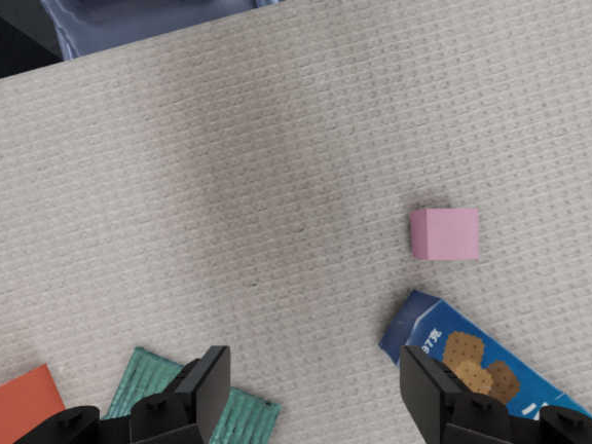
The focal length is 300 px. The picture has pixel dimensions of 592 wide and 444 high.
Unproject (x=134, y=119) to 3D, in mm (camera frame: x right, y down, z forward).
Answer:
(-128, -81, 245)

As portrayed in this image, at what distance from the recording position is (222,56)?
0.798ft

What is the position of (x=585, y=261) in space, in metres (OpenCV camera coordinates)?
(0.227, 0.031, 0.226)

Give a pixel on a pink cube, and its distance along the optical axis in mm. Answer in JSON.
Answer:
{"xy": [453, 225], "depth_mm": 198}

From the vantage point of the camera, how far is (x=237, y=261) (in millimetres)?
239

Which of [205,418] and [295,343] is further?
[295,343]

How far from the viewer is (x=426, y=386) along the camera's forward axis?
95 mm

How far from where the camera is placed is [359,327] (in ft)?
0.764

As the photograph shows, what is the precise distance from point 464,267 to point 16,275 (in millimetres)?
350

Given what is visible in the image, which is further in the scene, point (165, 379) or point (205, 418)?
point (165, 379)

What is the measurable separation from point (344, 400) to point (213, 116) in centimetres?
24.5

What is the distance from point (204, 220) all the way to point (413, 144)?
0.176m

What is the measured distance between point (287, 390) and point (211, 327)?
0.251 ft

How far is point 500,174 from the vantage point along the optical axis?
9.10 inches

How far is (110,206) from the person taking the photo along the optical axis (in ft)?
0.801

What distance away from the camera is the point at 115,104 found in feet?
0.807

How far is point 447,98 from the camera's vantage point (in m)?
0.234
